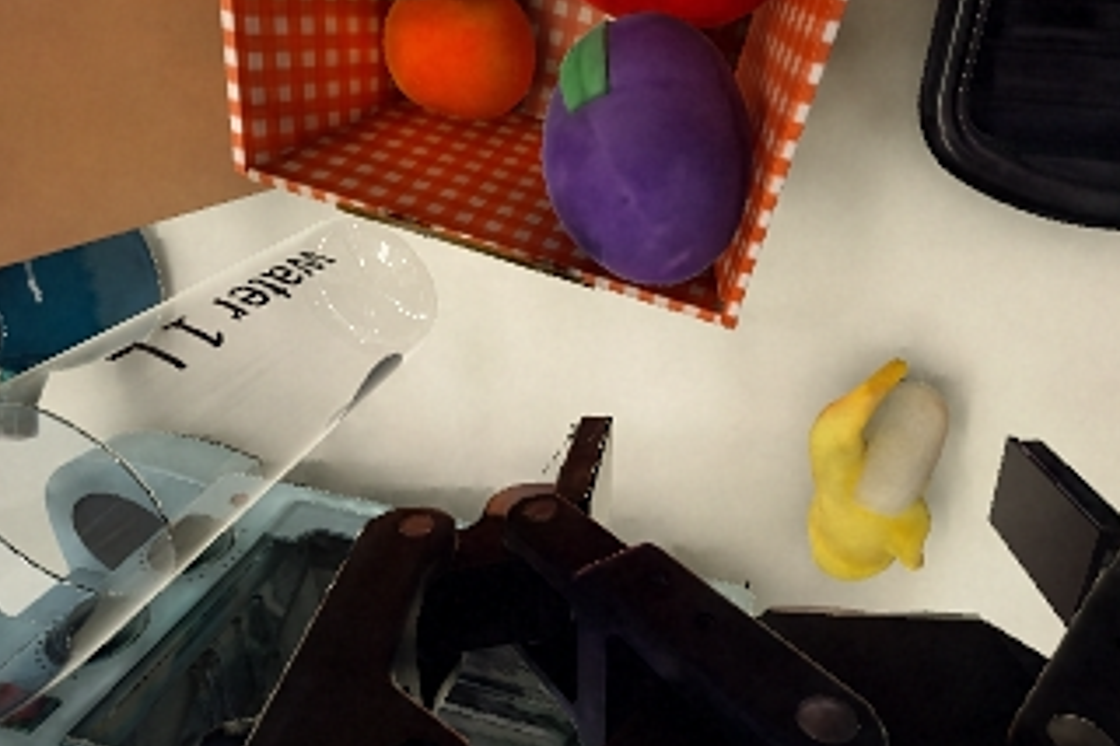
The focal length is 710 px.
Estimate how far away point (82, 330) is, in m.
0.37
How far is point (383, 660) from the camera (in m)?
0.08
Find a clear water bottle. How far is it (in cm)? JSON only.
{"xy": [190, 390], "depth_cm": 22.8}
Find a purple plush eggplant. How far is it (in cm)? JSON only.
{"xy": [638, 183], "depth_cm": 20.4}
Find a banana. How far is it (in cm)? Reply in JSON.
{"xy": [876, 520], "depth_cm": 32.5}
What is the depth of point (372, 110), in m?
0.28
